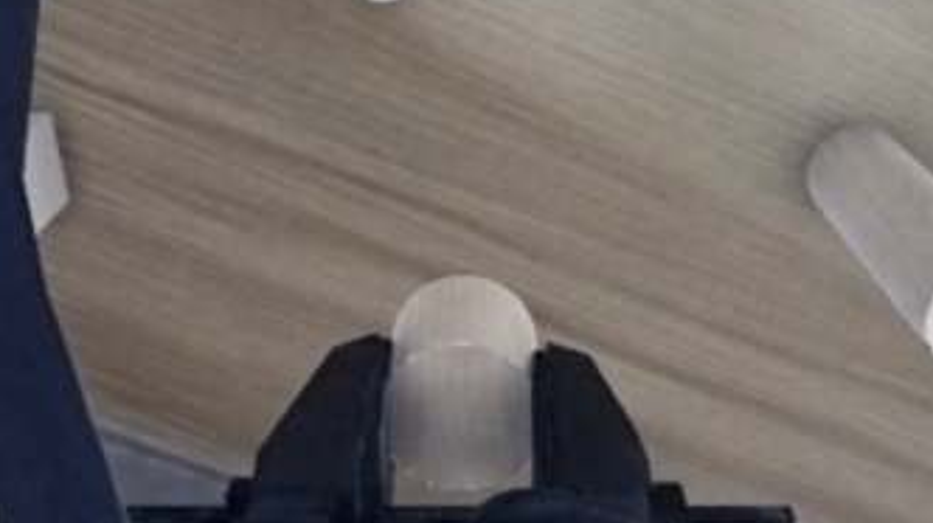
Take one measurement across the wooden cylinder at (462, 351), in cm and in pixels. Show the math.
True size ~ 4.0 cm
Endpoints: (455, 489), (467, 275)
Size in the image = sqrt((467 - 455)**2 + (489 - 275)**2) = 214 px
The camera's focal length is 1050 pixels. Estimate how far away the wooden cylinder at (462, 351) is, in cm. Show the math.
Distance from the camera = focal length * true size / size in the image = 1050 * 4.0 / 214 = 19.6 cm
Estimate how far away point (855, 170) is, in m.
0.295
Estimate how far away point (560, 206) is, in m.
0.327
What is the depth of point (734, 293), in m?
0.337
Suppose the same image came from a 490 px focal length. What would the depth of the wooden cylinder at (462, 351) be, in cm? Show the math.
Distance from the camera = focal length * true size / size in the image = 490 * 4.0 / 214 = 9.2 cm
